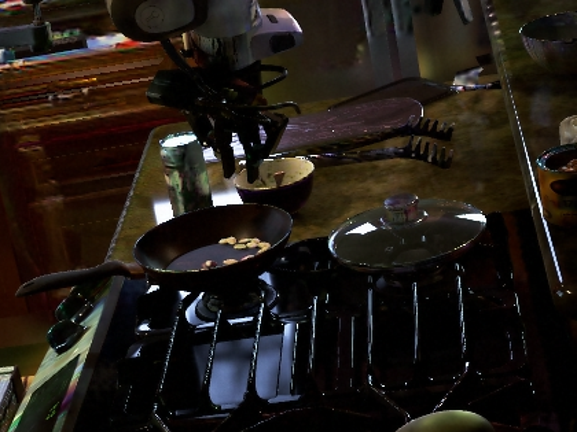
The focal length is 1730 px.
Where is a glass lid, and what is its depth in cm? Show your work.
Location: (404, 236)
Endpoints: (328, 238), (486, 227)
Size in pixels = sqrt((486 - 328)^2 + (238 - 227)^2) = 158 px
Physical size ≈ 19.1 cm
Distance = focal length * physical size / size in pixels = 1730 * 19.1 / 158 = 209.1 cm
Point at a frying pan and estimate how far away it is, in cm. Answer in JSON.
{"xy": [157, 248], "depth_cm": 219.2}
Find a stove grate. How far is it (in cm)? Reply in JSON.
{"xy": [318, 320], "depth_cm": 201.6}
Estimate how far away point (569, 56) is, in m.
2.155
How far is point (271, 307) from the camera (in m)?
2.136
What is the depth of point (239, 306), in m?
2.127
